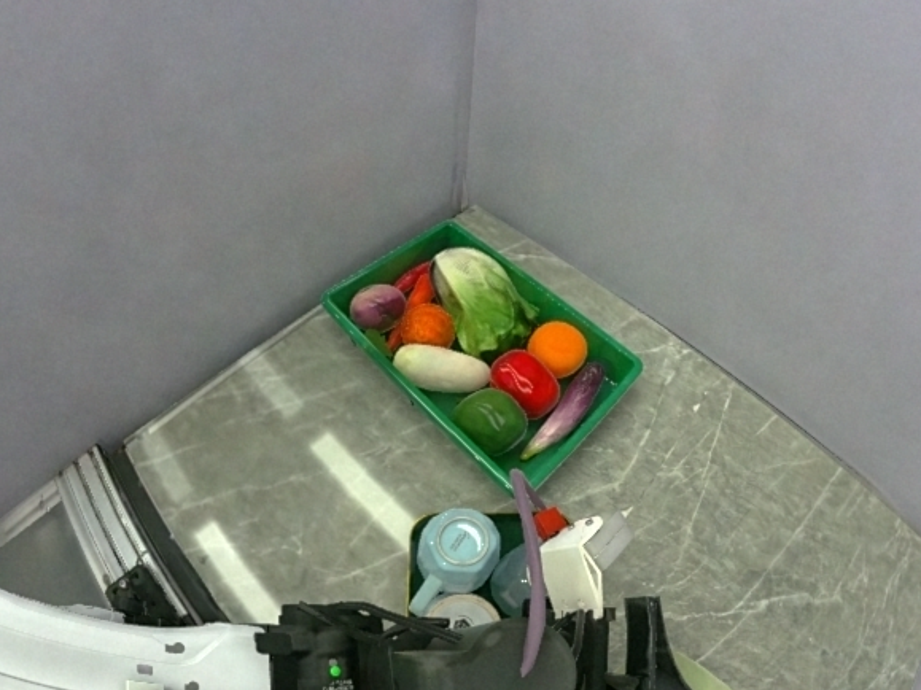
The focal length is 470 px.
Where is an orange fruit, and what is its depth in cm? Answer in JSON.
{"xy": [559, 341], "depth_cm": 58.0}
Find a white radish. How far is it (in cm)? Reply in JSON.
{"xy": [470, 374], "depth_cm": 57.9}
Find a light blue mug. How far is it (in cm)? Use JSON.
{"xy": [446, 539], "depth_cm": 38.2}
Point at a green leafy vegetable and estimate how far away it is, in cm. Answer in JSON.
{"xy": [490, 306], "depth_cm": 61.8}
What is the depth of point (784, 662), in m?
0.33
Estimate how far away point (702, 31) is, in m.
0.40
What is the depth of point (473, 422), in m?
0.52
